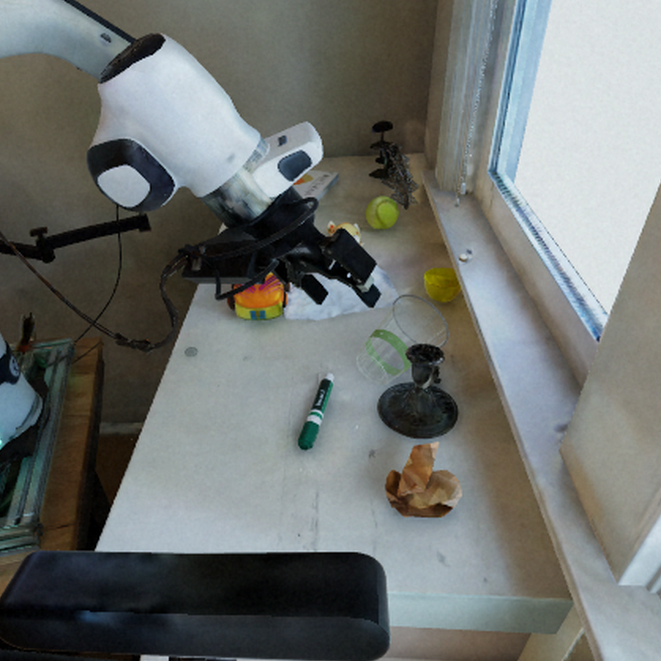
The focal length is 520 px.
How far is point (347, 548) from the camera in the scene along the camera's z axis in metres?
0.505

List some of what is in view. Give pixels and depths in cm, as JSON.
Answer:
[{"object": "dark metal candle holder", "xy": [398, 403], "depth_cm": 64.6}, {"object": "clear cup", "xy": [409, 324], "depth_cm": 67.7}]

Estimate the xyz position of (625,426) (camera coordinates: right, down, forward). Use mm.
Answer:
(207, 71, 402)

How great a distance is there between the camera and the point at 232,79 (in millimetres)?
1272

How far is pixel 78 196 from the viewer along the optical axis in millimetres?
1440

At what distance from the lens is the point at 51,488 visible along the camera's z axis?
0.813 m

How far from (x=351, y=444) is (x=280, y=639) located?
0.406 m

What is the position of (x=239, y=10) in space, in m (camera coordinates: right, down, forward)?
(-0.232, -0.740, 1.185)

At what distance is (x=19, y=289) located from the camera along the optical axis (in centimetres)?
161.8

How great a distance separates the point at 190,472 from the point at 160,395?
0.466ft

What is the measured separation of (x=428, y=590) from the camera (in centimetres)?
47.5

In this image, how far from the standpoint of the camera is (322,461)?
588mm

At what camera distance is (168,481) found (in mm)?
561

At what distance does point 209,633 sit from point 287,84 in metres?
1.308
